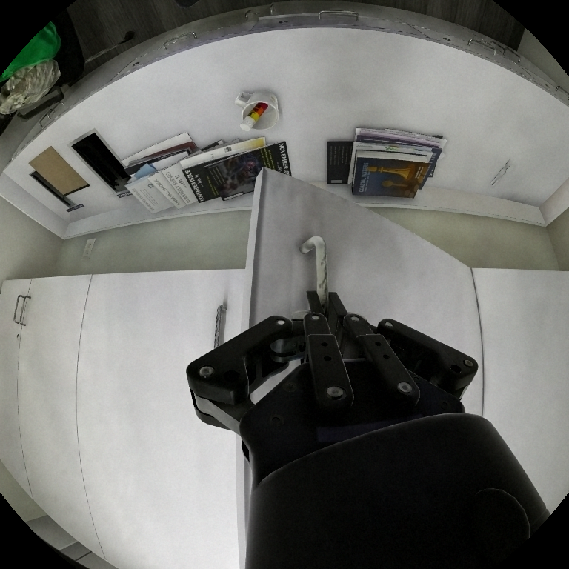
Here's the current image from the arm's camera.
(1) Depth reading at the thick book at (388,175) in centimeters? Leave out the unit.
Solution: 68.3
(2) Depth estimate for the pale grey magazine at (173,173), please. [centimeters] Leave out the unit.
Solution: 69.3
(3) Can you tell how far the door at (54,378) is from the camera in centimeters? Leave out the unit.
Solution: 42.0
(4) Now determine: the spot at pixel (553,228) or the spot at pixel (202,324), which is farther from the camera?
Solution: spot at pixel (553,228)
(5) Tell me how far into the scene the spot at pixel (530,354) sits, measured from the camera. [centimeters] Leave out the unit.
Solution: 30.7
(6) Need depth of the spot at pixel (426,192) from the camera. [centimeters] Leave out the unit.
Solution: 79.9
